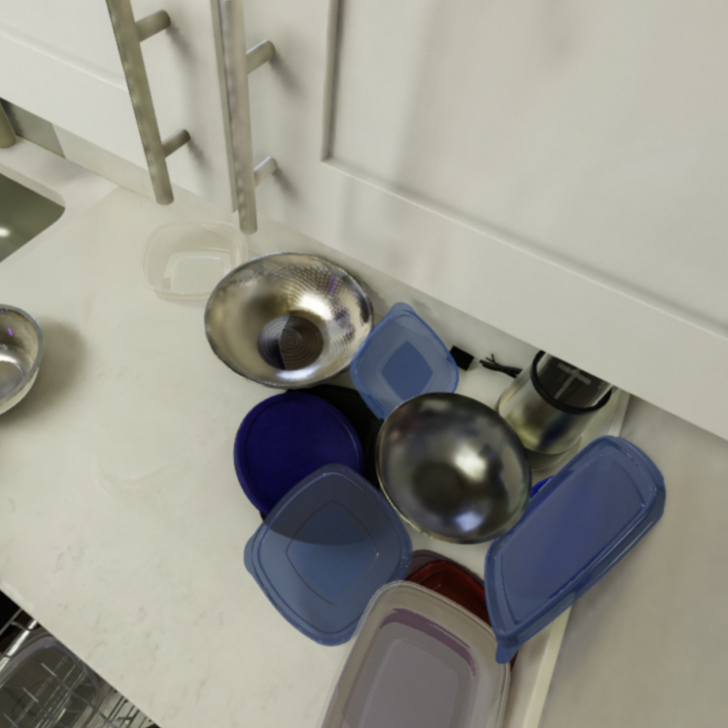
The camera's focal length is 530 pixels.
point 267,128 distance from viewpoint: 31.8 cm.
the blue lid at 358,554 depth from viewpoint: 67.9 cm.
depth at point 697,89: 20.8 cm.
distance from camera to point 442,7: 22.6 cm.
